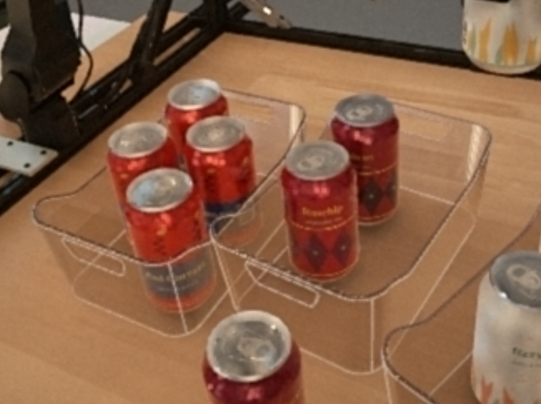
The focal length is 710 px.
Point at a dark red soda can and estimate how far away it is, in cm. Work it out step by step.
Location: (315, 170)
Endpoints: (285, 213), (357, 209)
Span in pixels = √((357 - 285)² + (213 - 209)²) = 72 px
True span ≈ 6.3 cm
Distance from the camera = focal length · true span / span in pixels = 710 · 6.3 / 72 = 62.1 cm
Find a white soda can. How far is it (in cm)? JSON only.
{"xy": [528, 301], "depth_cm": 46.3}
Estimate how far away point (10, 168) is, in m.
0.822
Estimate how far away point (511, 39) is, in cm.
50.5
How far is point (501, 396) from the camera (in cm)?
50.1
